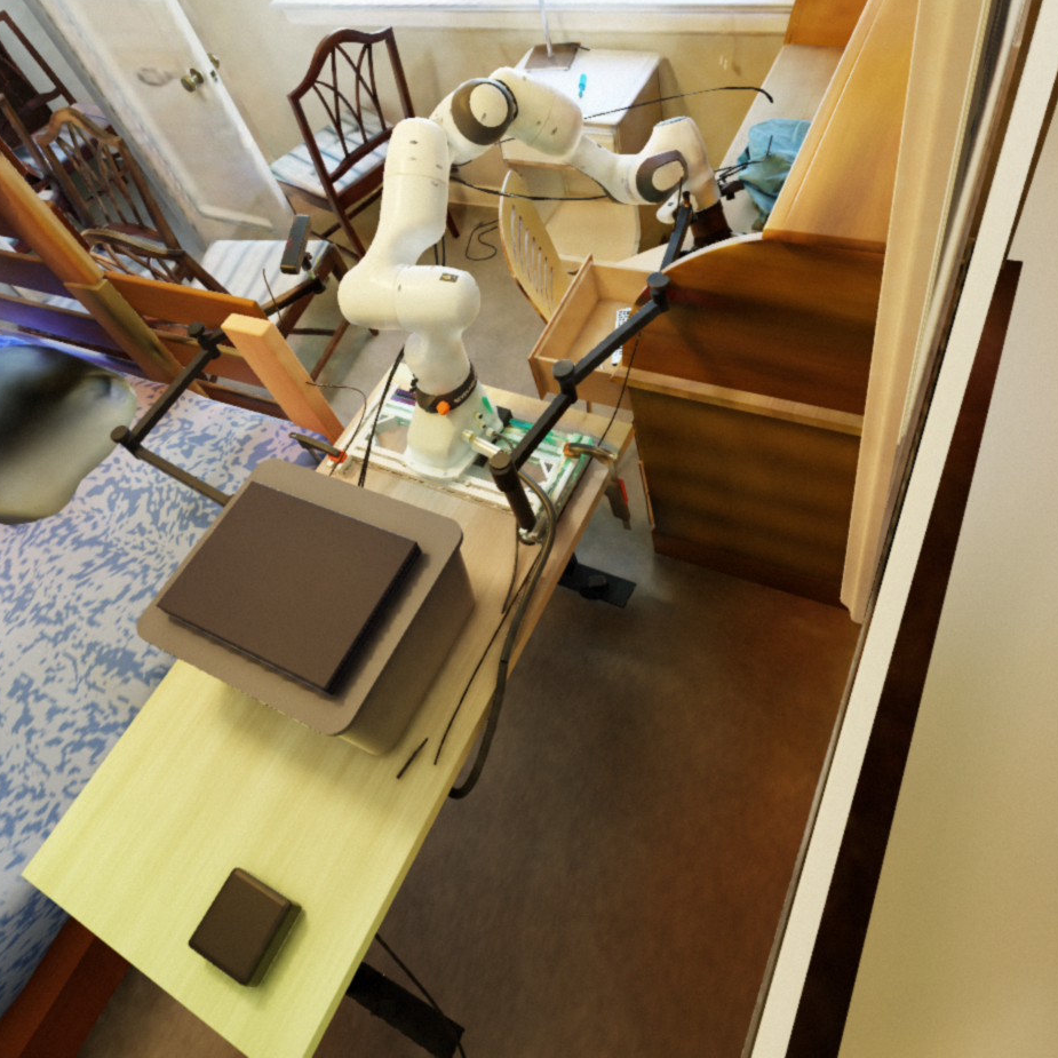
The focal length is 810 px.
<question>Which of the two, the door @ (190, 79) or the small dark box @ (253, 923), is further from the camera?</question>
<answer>From the camera's viewpoint, the farther of the door @ (190, 79) and the small dark box @ (253, 923) is the door.</answer>
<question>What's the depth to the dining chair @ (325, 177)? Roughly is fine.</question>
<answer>From the viewpoint of this photo, the dining chair @ (325, 177) is 2.8 meters away.</answer>
